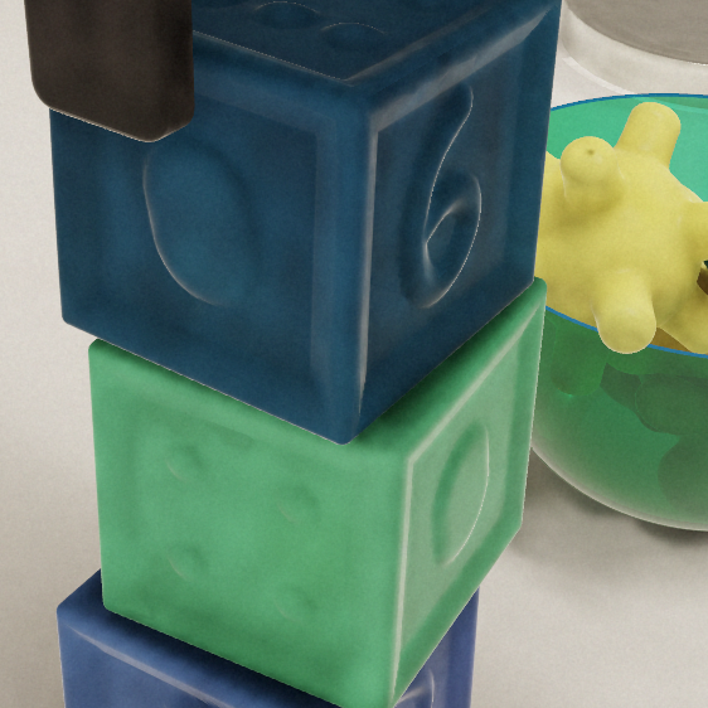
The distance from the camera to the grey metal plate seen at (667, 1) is 73.4 centimetres.
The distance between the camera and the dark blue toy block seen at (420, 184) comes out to 21.7 centimetres.
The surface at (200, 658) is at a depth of 26.8 centimetres.
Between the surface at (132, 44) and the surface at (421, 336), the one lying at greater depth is the surface at (421, 336).
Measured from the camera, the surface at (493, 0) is 22.5 centimetres away.
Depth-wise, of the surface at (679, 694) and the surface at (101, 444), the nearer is the surface at (101, 444).
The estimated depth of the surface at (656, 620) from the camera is 42.9 centimetres.
